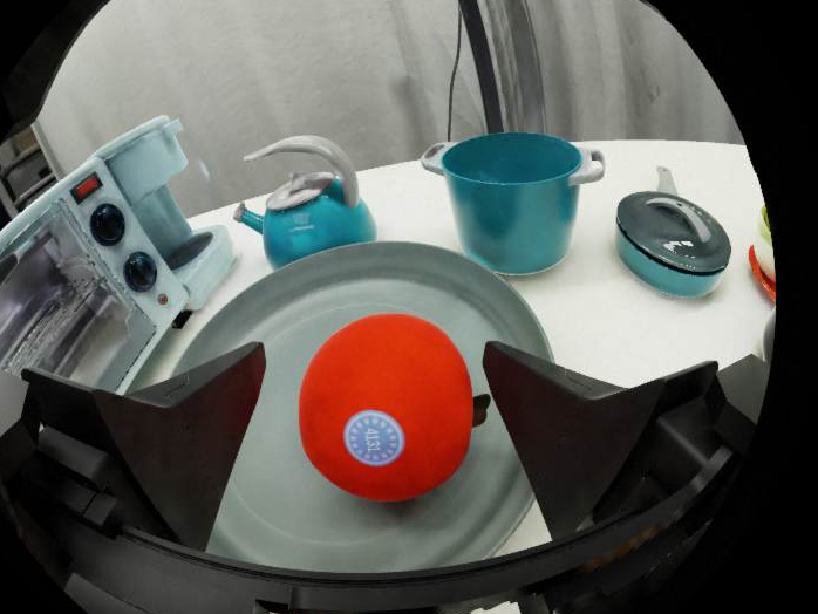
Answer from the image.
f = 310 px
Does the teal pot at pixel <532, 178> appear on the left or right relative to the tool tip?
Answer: Right
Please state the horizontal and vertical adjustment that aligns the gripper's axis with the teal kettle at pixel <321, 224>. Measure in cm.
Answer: Left by 3.9 centimetres; up by 2.8 centimetres
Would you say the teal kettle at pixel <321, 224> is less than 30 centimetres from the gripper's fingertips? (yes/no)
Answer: Yes
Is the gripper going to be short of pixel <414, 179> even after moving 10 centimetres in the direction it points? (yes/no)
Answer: Yes
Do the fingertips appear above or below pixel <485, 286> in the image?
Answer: Below
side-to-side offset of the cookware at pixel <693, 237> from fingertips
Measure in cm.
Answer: Right by 23.8 centimetres
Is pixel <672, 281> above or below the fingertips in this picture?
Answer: Above
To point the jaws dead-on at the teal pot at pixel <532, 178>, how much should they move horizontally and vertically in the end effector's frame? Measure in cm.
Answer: Right by 15.8 centimetres; up by 7.6 centimetres
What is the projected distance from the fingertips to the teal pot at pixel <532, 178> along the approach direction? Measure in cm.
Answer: Approx. 17.6 centimetres
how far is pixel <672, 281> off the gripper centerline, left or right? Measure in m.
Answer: Right by 0.212 metres
